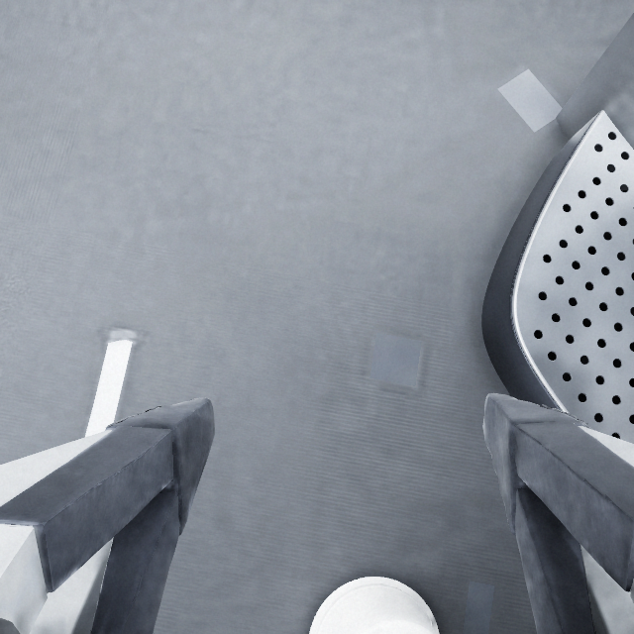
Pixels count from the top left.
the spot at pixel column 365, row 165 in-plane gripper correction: 0.9 cm right, 1.1 cm up.
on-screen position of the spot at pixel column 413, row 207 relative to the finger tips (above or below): Above.
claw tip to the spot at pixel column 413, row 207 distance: 16.5 cm.
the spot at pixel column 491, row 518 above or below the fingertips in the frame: Below.
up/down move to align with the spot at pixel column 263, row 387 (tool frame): 6.3 cm down.
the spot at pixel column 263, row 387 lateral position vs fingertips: 3.2 cm left.
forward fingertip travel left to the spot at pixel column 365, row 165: 17.1 cm.
